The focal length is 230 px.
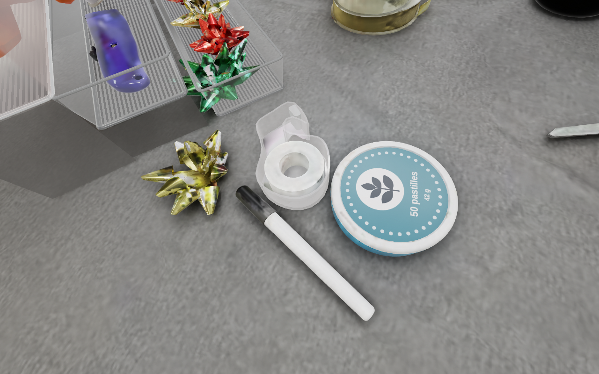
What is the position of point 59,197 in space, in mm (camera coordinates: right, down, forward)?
(-198, 9, 192)

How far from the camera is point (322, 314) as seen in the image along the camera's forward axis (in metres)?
0.139

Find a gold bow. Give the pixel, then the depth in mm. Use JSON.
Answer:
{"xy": [208, 178], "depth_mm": 184}

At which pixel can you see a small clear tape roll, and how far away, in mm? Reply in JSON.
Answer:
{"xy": [289, 154], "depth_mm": 169}

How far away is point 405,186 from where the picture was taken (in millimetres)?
149

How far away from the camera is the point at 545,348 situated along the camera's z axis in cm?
12.4

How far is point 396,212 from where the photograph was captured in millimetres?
142

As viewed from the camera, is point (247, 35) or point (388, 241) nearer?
point (388, 241)

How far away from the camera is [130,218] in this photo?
0.178 m

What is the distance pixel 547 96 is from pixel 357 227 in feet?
0.691

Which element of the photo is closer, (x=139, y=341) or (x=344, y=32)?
(x=139, y=341)

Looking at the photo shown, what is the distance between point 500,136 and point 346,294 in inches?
6.82

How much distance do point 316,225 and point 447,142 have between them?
0.124 m

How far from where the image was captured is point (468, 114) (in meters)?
0.196

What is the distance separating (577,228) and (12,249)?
0.395 m

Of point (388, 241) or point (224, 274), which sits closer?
point (388, 241)

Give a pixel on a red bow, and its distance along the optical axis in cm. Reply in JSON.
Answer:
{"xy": [230, 39], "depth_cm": 23.2}

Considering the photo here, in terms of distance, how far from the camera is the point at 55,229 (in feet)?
0.588

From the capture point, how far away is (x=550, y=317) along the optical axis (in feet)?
0.426

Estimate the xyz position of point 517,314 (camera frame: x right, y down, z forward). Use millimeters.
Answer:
(123, 72, 132)
